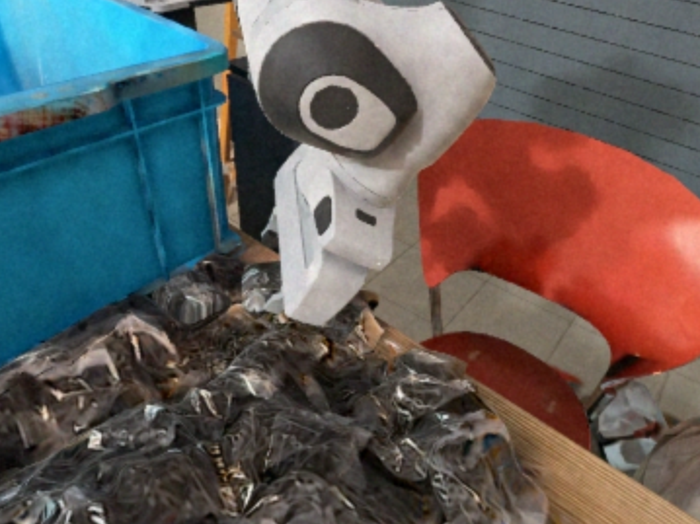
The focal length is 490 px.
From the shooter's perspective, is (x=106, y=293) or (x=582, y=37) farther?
(x=582, y=37)

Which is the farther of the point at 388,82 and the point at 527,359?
the point at 527,359

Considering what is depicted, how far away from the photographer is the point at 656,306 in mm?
772

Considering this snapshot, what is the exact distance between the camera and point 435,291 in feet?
3.138

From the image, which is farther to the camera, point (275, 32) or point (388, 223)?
point (388, 223)

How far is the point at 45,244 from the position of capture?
0.431m

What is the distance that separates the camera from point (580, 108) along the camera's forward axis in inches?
71.79

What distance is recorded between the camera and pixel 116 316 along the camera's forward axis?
46.4 cm

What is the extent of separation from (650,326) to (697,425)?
272 mm

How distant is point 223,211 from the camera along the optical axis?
23.91 inches

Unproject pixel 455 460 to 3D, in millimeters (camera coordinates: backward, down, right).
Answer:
(-343, 142, 75)

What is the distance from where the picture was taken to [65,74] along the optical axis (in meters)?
0.692

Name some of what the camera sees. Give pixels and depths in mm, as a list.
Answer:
- chair [593, 263]: 849 mm

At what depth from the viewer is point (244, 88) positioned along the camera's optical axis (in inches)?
23.67

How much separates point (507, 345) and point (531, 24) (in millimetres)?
1366

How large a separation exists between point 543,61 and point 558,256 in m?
1.247

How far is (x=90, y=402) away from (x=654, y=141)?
1.909 metres

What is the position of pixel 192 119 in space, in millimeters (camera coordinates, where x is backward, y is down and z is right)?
(-487, -138, -153)
